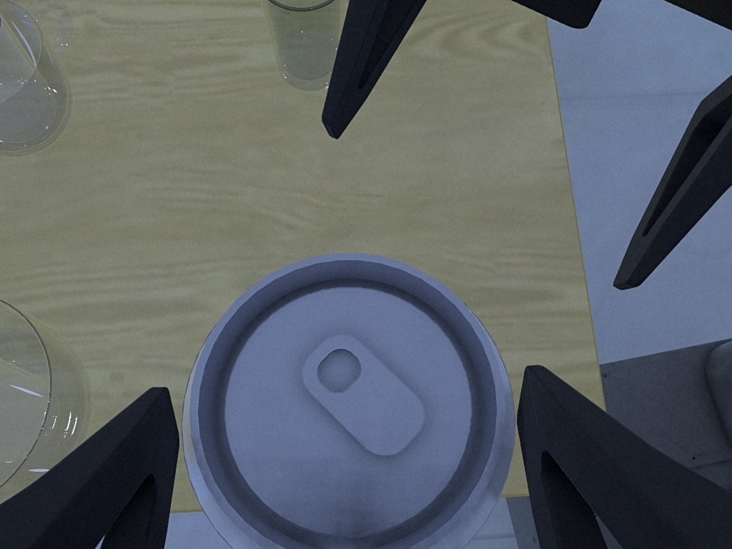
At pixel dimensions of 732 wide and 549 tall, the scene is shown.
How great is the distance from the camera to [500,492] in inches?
4.85

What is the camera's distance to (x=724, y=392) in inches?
33.76

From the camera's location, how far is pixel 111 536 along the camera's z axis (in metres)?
0.101

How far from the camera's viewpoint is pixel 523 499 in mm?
909

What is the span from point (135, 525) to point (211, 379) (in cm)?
2.7

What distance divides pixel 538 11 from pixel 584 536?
173 millimetres

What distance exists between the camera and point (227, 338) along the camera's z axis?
0.120m

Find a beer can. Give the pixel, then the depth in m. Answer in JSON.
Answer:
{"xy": [363, 448], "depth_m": 0.115}

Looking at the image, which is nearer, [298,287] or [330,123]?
[298,287]

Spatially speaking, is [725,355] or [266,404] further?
[725,355]

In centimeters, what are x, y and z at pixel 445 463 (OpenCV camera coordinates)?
(1.4, 3.4, 11.4)

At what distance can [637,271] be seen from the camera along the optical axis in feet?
0.541

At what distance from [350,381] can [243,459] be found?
2.3 cm

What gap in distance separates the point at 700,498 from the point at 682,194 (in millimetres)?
109

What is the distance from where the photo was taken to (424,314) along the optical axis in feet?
0.406

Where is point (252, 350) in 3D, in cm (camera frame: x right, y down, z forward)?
(-2.1, 1.4, 12.1)

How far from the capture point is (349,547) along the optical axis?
111mm

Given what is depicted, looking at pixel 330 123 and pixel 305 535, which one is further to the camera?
pixel 330 123
